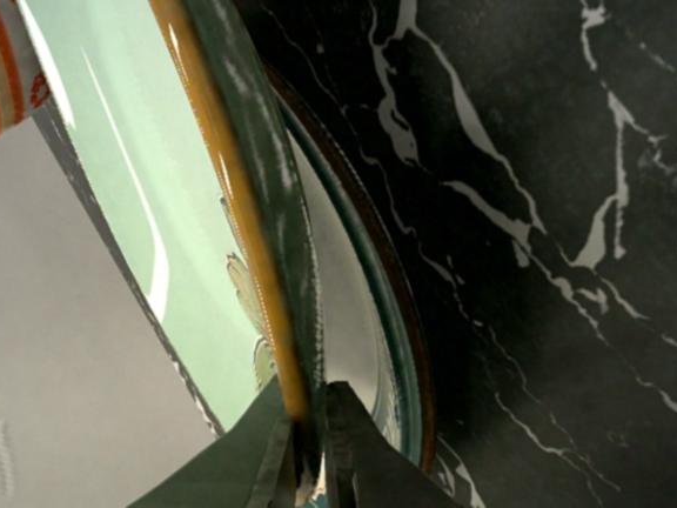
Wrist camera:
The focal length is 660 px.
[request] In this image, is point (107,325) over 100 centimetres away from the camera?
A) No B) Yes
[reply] A)
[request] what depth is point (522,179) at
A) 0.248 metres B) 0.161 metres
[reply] B)
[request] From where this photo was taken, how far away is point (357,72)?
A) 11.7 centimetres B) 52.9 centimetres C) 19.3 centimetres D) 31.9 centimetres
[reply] C)
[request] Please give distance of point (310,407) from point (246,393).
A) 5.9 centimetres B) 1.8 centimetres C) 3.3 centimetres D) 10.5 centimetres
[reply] D)
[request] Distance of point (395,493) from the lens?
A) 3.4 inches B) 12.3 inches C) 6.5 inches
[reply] A)
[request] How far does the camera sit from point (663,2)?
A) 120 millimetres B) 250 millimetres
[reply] A)
